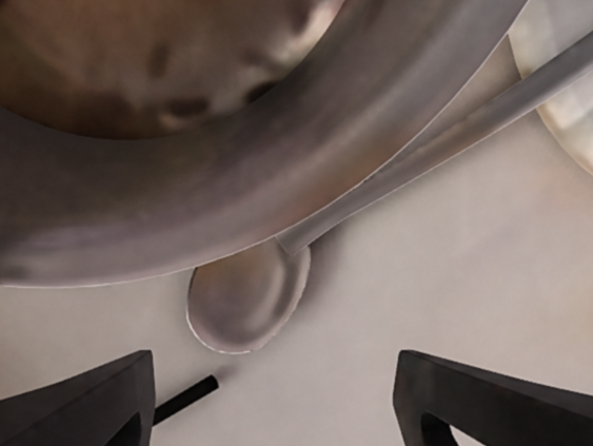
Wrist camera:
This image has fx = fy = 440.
The depth of the point at (406, 142) is 0.09 meters.
The real-world distance between the steel spoon at (226, 323) and the point at (61, 23) is approximately 0.11 meters.
Looking at the point at (212, 46) and the point at (430, 372), the camera sits closer to the point at (430, 372).
Taking depth into account, the point at (430, 372) and the point at (406, 142) are 0.04 meters apart.
